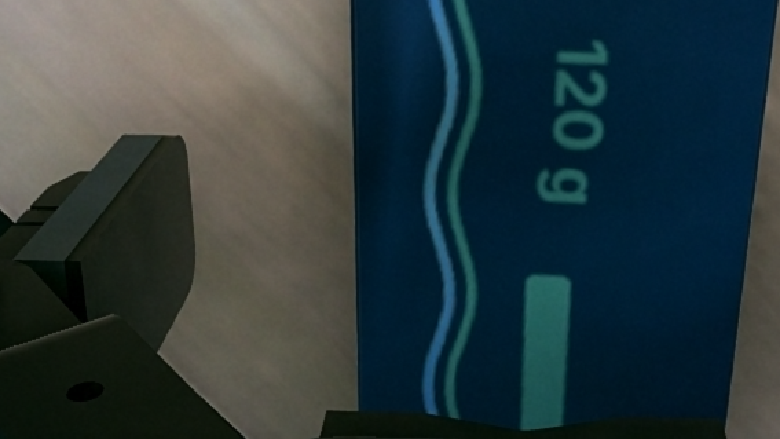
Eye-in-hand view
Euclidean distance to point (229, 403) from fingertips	3.5 in.
